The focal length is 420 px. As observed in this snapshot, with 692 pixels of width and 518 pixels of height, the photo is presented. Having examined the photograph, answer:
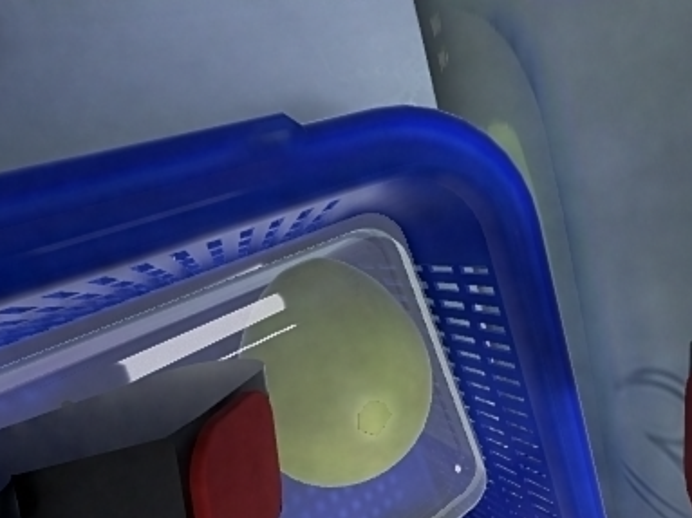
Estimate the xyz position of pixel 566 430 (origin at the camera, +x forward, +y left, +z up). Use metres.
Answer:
(0.126, -0.078, -0.059)

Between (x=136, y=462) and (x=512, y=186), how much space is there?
100 millimetres

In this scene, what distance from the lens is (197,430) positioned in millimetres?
83

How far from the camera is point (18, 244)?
87mm

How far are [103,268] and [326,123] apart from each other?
49 millimetres

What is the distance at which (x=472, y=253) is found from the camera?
0.130 meters

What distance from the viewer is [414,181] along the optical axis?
11.7cm

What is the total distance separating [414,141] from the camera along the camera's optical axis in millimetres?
103

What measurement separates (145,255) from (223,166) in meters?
0.022

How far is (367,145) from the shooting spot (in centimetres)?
10.0

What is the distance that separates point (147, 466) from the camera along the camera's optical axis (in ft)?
0.250

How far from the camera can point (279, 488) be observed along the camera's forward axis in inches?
4.17

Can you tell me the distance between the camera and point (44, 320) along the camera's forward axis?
14.5 centimetres

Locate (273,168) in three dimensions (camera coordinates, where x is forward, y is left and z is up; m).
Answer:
(0.095, 0.010, 0.018)

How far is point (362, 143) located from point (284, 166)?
1.7cm

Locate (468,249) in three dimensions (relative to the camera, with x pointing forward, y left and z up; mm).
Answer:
(131, -43, 4)
